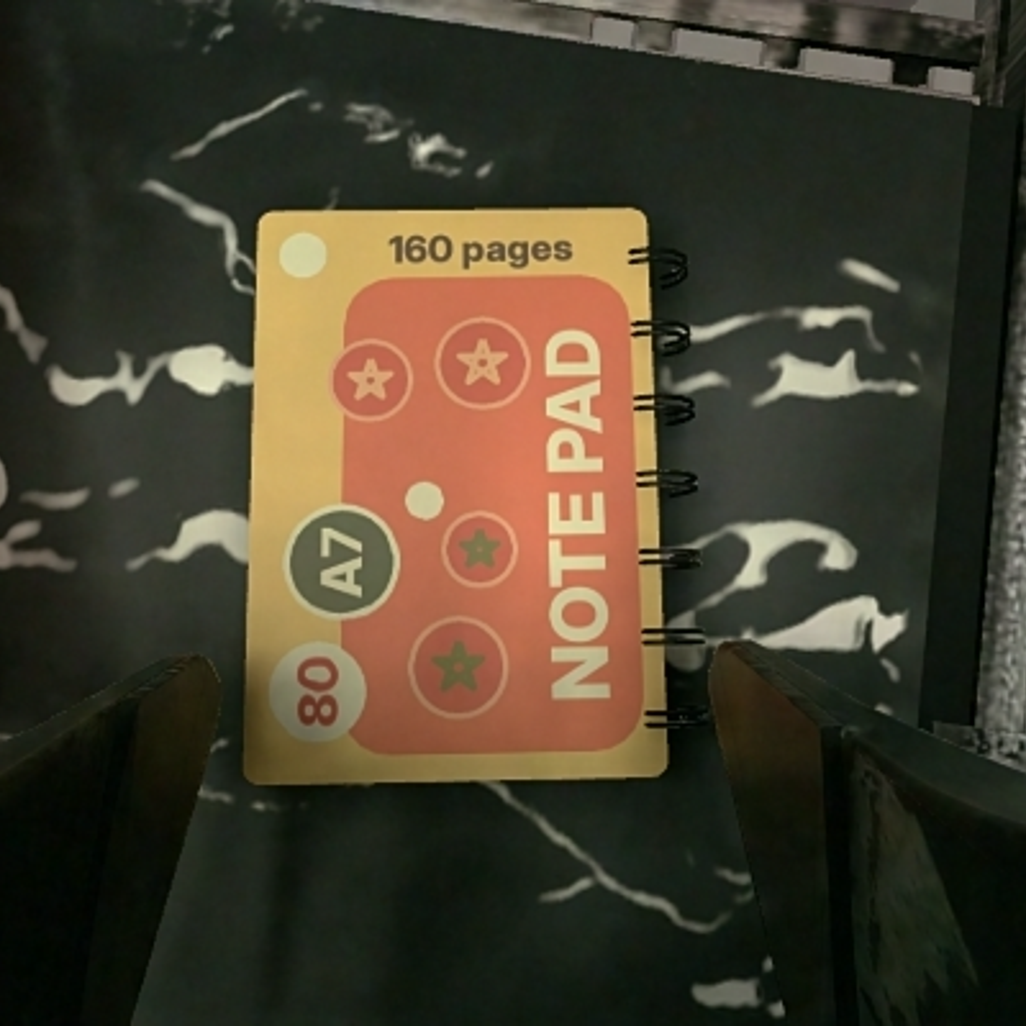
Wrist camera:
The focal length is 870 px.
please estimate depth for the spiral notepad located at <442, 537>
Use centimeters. It's about 16.0 cm away.
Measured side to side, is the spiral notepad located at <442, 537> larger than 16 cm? No.
